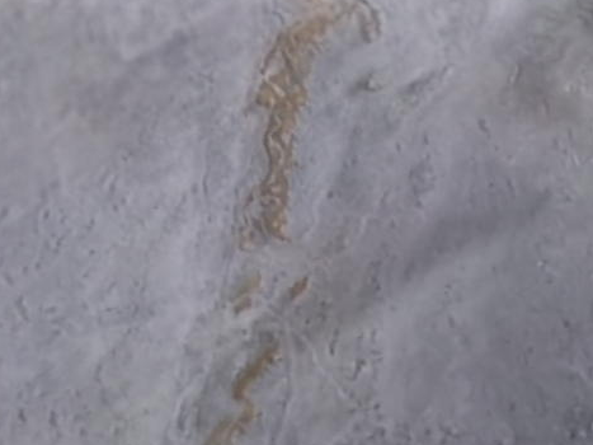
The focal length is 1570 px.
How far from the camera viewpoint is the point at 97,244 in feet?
0.99

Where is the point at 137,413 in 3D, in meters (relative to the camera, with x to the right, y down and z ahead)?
(-0.029, 0.035, 0.287)

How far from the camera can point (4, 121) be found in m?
0.32

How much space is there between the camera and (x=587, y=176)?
0.985ft

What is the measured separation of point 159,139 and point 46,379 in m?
0.05

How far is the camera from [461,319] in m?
0.29

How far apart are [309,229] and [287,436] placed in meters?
0.04

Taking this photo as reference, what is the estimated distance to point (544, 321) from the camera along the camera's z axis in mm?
288

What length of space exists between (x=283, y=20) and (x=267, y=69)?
0.47 inches

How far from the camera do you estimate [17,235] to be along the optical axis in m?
0.30

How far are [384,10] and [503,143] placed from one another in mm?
39

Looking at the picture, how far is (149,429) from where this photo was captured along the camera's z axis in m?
0.29

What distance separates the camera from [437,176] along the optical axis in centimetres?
30.3

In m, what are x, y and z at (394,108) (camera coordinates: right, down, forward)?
(0.019, -0.022, 0.310)

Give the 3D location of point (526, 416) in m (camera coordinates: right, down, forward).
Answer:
(0.041, 0.035, 0.281)

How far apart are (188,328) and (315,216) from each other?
0.03m

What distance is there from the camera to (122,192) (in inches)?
12.09
